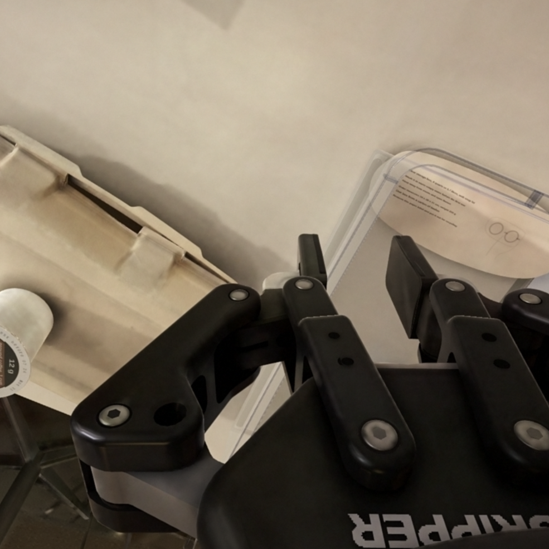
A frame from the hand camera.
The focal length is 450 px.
Distance of the spot at pixel (384, 466) from the lens?
a) 6.8cm
b) 4.7cm
-> a
What's the depth of the spot at pixel (247, 110) in this frame?
a) 50.4cm
b) 88.4cm
c) 155.3cm
d) 28.7cm
-> d
How much further from the camera does the spot at pixel (146, 324) appear to be than the spot at pixel (471, 364)?
a) 4.9cm
b) 18.9cm
c) 9.6cm
d) 2.5cm
-> b
What is the distance between the camera and the spot at pixel (150, 150)?
a) 30.0cm
b) 17.2cm
-> a
